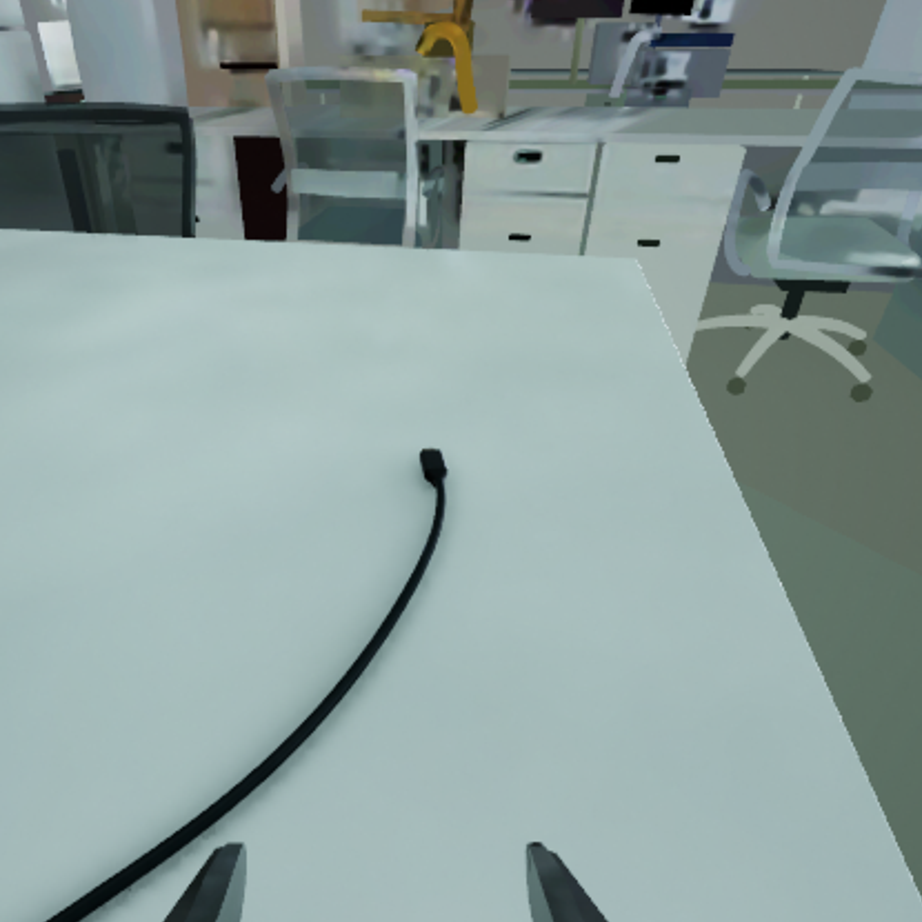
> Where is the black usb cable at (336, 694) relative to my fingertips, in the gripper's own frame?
1.7 centimetres to the left / 6.2 centimetres down / 15.0 centimetres forward.
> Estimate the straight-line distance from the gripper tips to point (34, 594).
26.9 centimetres.
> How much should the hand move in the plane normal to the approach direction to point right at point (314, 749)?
2.4 centimetres to the left / 7.6 centimetres down.
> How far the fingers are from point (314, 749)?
15.7 centimetres.
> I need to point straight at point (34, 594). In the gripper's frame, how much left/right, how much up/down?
16.5 centimetres to the left / 4.4 centimetres down.
